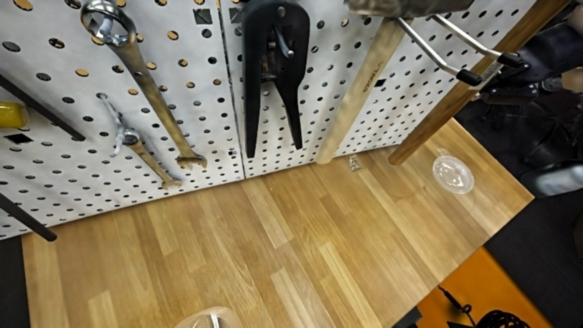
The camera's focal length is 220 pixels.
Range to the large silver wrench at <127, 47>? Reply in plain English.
Seen from the camera, the large silver wrench at <127, 47> lies at a depth of 14.1 cm.
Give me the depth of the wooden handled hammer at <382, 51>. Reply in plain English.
From the lens, the wooden handled hammer at <382, 51> is about 19.9 cm away.
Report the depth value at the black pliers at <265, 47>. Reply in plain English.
The scene depth at the black pliers at <265, 47> is 18.4 cm.
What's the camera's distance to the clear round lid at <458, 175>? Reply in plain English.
The z-distance from the camera to the clear round lid at <458, 175> is 48.2 cm.
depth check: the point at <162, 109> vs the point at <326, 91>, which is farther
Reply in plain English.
Between the point at <162, 109> and the point at <326, 91>, the greater distance from the camera belongs to the point at <326, 91>.
